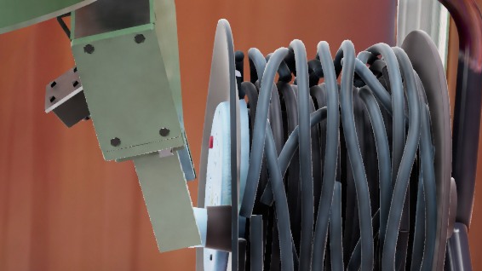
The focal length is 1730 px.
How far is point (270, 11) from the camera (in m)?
1.518
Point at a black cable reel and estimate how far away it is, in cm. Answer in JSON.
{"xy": [295, 239], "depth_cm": 104.9}
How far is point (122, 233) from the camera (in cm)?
146.2
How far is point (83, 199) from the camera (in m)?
1.437
